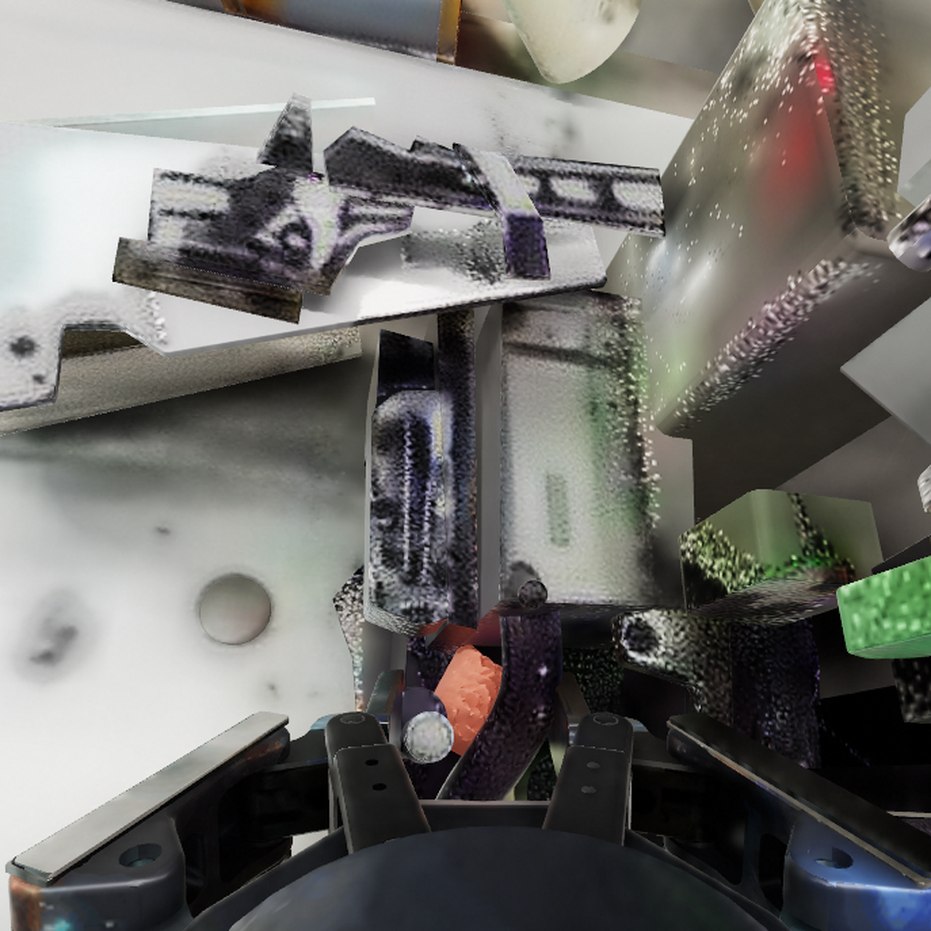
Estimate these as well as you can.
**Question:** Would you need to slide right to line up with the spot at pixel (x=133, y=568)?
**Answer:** no

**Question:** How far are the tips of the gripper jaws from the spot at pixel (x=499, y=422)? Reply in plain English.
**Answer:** Straight-line range from the fingertips to the spot at pixel (x=499, y=422): 81 millimeters.

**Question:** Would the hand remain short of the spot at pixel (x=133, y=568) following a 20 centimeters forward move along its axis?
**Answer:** no

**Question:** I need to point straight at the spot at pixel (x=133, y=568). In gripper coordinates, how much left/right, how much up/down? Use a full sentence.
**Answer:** To center the spot at pixel (x=133, y=568) on the tool axis, the gripper moves 130 millimeters left and 27 millimeters up.

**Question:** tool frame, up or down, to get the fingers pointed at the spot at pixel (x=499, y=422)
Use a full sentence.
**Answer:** For pointing at the spot at pixel (x=499, y=422), the required vertical shift in the gripper's own frame is up.

